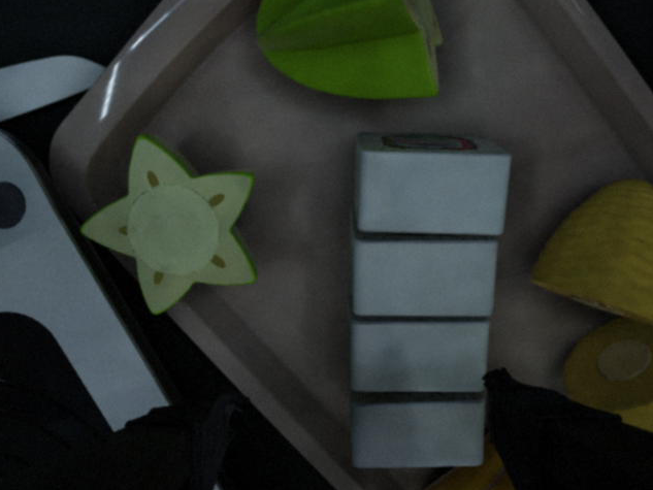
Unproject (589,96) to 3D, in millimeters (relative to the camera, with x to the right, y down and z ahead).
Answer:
(76, -43, 202)

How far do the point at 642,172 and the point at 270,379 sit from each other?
0.430 ft

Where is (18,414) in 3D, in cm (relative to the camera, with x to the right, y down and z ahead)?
(-9.1, 5.0, 20.0)

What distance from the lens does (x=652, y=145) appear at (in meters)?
0.199

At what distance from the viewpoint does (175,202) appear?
0.182m

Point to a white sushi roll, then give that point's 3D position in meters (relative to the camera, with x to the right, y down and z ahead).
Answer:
(415, 177), at (0.022, -0.017, 0.174)

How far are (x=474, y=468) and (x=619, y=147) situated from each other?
0.107 m

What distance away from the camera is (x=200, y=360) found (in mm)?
232

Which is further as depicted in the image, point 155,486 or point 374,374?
point 374,374

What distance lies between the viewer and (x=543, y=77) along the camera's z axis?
201mm

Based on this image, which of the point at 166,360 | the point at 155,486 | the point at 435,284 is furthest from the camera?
the point at 166,360

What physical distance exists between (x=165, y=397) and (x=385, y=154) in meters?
0.095

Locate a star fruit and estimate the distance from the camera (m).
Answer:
(169, 215), 0.183 m

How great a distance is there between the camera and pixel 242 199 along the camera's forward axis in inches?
7.13

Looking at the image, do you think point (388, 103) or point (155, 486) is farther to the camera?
point (388, 103)

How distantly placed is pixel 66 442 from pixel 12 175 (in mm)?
80

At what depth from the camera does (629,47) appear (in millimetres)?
201

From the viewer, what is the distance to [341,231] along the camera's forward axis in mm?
216

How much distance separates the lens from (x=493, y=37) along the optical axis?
19.8cm
